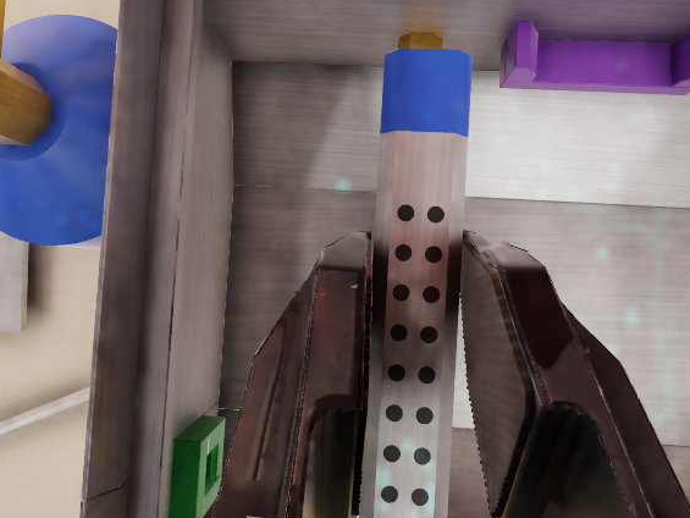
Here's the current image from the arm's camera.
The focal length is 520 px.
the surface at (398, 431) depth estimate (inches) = 4
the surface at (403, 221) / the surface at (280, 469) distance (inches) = 2
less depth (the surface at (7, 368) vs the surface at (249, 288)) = surface at (249, 288)
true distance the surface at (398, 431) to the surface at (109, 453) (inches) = 2
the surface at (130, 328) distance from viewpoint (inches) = 4
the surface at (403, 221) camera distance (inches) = 4
